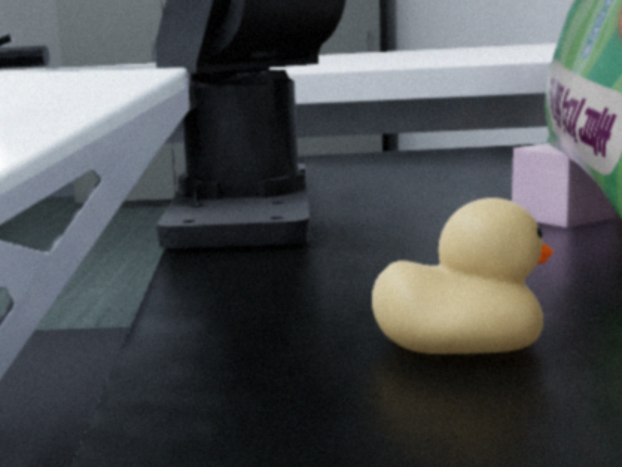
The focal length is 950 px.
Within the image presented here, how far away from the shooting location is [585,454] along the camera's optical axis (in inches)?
8.38

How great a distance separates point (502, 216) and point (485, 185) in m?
0.31

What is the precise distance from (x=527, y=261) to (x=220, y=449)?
0.350 feet

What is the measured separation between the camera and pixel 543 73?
813 millimetres

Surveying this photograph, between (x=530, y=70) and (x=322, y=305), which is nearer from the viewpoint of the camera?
(x=322, y=305)

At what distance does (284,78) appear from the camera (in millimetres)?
506

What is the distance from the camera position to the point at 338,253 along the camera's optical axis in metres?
0.41

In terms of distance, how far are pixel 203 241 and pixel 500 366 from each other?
0.19 meters

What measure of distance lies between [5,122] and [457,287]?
0.904ft

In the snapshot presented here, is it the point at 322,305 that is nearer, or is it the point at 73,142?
the point at 322,305

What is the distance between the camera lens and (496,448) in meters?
0.22

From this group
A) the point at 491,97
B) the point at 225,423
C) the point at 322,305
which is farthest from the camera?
the point at 491,97

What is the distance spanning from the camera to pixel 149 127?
46.4 cm

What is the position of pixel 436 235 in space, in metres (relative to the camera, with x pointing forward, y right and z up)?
(0.442, 0.058, -0.001)

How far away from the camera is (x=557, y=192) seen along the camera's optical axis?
448mm

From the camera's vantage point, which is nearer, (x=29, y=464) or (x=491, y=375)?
(x=491, y=375)

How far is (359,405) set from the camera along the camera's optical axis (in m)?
0.24

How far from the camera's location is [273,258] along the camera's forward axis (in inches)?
16.17

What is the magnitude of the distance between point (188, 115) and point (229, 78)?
1.18 inches

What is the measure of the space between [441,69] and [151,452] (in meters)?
0.64

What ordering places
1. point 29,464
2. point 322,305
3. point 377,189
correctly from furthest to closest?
point 29,464 > point 377,189 > point 322,305

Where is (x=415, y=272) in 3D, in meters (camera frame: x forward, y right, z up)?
(0.277, 0.030, -0.011)

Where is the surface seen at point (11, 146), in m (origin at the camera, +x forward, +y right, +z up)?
(0.443, -0.141, 0.041)
